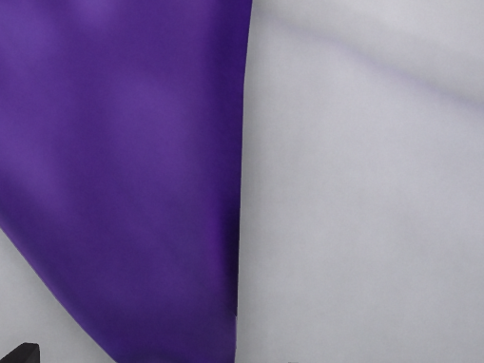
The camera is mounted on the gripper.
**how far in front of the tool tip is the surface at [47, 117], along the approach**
Approx. 4.6 cm

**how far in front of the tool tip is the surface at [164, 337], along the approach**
Approx. 2.2 cm

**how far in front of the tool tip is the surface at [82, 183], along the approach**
Approx. 3.9 cm

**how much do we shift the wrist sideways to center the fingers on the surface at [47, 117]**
Left: 3.0 cm

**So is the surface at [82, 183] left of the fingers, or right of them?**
Left

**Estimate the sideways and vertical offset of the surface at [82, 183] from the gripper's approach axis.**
Left: 2.1 cm, up: 2.0 cm

